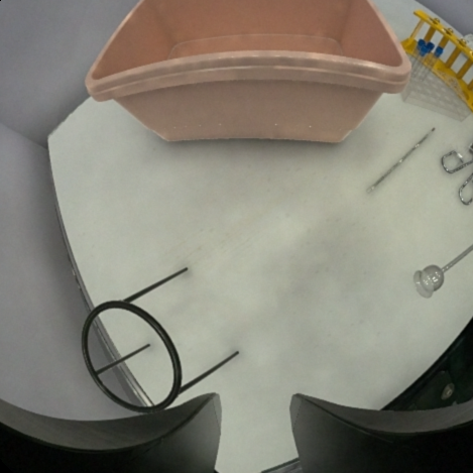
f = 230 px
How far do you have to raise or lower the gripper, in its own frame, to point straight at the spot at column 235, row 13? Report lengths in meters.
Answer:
The gripper's vertical error to the spot at column 235, row 13, expressed in its own frame, is 0.333 m up.
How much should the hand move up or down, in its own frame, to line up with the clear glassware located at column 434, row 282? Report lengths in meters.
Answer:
The up/down move of the end effector in its own frame that lines it up with the clear glassware located at column 434, row 282 is 0.013 m down.
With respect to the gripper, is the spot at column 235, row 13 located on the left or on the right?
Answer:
Left!
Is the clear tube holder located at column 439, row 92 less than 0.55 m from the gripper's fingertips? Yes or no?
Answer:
Yes
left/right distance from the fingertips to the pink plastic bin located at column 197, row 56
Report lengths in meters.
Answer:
About 0.037 m left, I think.
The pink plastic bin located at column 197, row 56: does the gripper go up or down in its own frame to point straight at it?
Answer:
For pointing at the pink plastic bin located at column 197, row 56, the required vertical shift in the end effector's frame is up.
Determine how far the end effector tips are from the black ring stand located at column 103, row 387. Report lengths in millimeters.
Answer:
Around 122 mm to the black ring stand located at column 103, row 387.
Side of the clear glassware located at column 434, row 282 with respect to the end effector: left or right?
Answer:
Right, judging by the image.
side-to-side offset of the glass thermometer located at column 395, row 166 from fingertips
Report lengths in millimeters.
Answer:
Best guess: 186 mm right.
